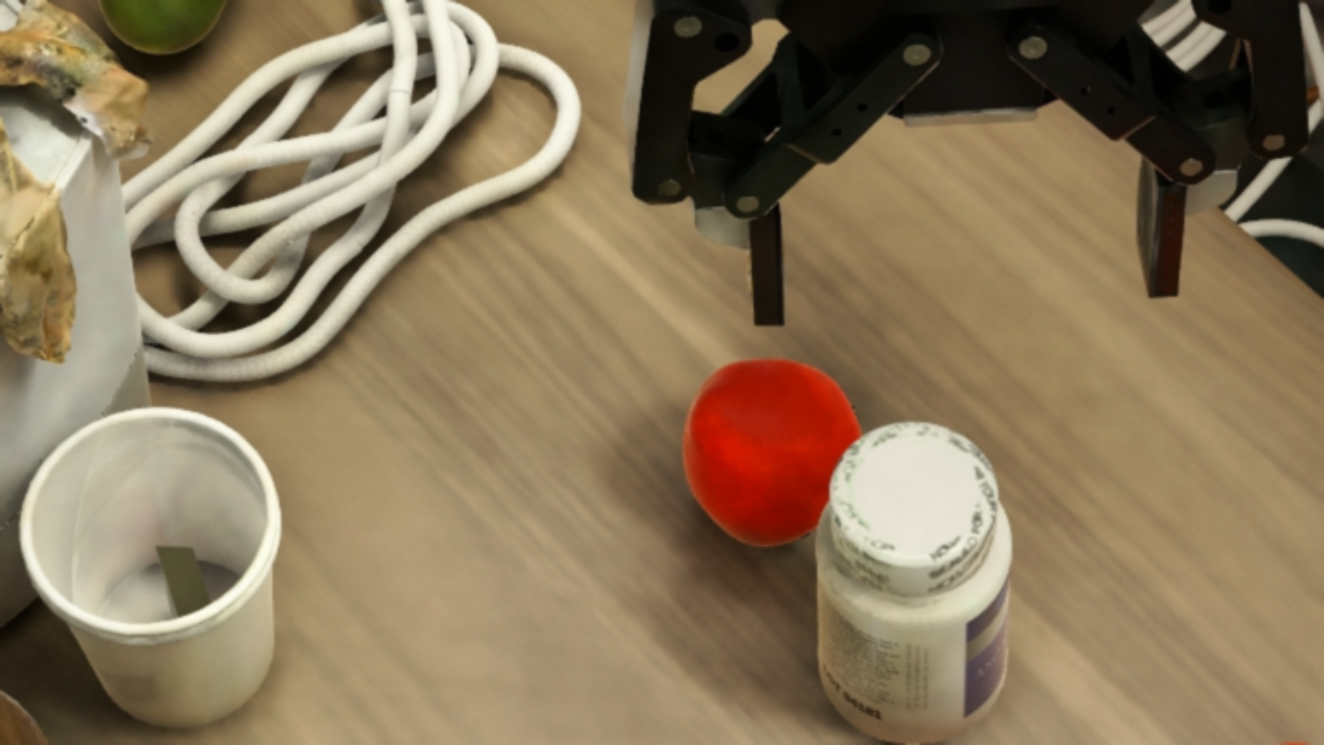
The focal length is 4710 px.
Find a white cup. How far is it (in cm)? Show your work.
Position in the image: (90, 540)
Edge pixels: (81, 427), (260, 684)
Apparent size = sqrt((260 - 81)^2 + (684 - 427)^2) = 313 px
Actual size: about 8.0 cm
Distance = focal length * actual size / apparent size = 4710 * 8.0 / 313 = 120.4 cm
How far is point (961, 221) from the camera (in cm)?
122.7
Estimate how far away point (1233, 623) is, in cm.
116.0
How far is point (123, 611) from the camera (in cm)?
116.6
